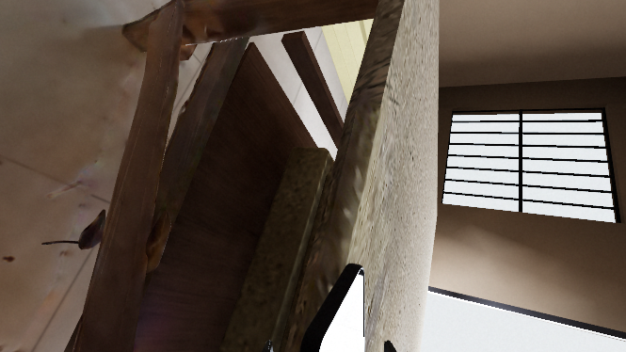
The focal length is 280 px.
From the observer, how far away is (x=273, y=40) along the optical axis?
1.505 metres

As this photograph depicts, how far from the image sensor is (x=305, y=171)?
86.9 cm

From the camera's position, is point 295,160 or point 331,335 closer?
point 331,335

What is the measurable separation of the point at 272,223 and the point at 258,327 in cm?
27.5

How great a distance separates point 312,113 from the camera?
195.8 centimetres

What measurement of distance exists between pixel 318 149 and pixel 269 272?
403 mm

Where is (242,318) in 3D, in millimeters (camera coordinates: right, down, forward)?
(-184, 372, 710)

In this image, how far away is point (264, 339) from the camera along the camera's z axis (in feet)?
2.186

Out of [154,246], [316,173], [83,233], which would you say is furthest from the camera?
[316,173]

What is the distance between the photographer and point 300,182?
856 mm

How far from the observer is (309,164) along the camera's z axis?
0.878 meters

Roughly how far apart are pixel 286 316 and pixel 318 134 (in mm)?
1516

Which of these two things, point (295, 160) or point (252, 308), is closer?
point (252, 308)

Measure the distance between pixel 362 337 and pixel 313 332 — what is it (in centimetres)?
9.6

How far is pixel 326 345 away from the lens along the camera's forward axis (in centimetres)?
14.2

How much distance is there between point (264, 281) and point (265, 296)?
40 millimetres

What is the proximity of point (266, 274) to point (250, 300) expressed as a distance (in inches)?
3.06

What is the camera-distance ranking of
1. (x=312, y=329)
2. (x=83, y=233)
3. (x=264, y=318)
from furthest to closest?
1. (x=264, y=318)
2. (x=83, y=233)
3. (x=312, y=329)

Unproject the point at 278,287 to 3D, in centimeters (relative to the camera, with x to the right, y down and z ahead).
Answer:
(-9.1, 29.2, 71.6)

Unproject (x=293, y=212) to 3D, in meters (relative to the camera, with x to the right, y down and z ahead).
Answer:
(-0.058, 0.107, 0.813)

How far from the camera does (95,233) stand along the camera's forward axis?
1.531ft

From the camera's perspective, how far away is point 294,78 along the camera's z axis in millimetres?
1716

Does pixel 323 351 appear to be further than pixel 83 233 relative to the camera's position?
No
